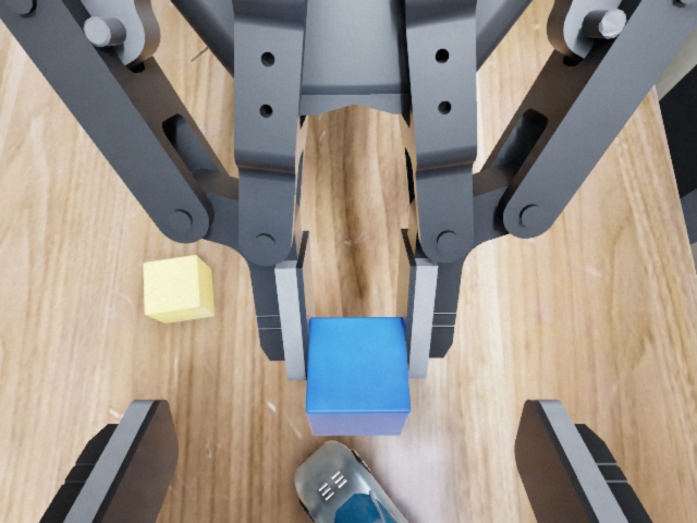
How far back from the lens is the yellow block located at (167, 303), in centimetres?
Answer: Around 21.7 centimetres
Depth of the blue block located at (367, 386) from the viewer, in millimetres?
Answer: Around 113 millimetres
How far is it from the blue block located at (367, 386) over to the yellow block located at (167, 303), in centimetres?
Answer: Around 13.7 centimetres
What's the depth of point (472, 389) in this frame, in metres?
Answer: Around 0.231 metres
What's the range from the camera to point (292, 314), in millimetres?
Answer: Around 116 millimetres
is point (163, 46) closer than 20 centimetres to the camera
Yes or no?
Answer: No
